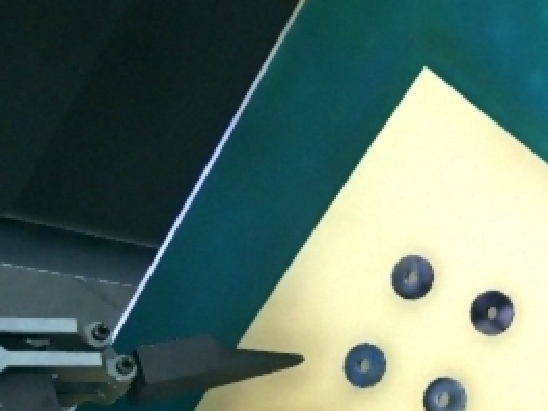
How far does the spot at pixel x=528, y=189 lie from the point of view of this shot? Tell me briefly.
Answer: 1.00 m from the camera.
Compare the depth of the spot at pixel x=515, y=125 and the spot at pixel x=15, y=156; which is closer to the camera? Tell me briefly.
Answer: The spot at pixel x=515, y=125 is the nearer one.
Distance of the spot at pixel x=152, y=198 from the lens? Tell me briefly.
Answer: Around 1.45 m.
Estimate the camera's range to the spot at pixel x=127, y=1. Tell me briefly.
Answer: Approximately 1.32 m.
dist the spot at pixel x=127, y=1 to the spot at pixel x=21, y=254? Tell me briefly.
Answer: The distance is about 0.14 m.
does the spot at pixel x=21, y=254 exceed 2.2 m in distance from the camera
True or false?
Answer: False
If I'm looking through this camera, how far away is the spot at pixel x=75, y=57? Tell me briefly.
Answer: 1.30 m or so.
